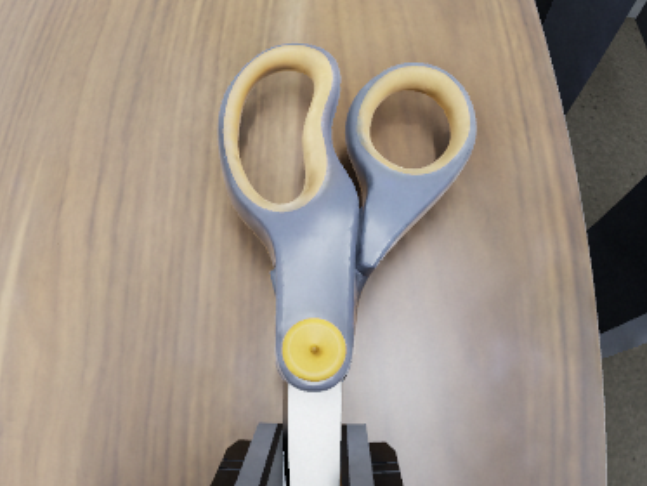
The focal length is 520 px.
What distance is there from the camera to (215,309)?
171 millimetres

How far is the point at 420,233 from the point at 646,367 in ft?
3.56

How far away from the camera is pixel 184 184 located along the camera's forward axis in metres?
0.19

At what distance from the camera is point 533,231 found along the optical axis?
0.583ft

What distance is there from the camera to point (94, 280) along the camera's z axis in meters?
0.18

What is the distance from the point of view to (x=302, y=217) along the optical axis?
0.14m

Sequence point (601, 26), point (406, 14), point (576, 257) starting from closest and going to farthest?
point (576, 257), point (406, 14), point (601, 26)

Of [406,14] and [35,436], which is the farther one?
[406,14]

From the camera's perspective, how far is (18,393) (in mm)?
162

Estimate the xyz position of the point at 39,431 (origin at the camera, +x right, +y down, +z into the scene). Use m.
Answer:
(-0.100, 0.065, 0.157)

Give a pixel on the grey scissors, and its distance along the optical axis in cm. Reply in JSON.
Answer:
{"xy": [318, 358], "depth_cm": 12.8}

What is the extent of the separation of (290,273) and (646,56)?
63.18 inches

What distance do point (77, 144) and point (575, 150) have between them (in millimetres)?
1226

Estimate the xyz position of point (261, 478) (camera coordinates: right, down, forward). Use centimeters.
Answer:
(-1.4, 5.0, 10.3)

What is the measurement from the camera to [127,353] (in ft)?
0.55

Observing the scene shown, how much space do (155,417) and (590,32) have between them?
88.0cm

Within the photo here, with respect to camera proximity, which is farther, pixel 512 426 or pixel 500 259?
pixel 500 259

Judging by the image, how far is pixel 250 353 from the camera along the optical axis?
166mm
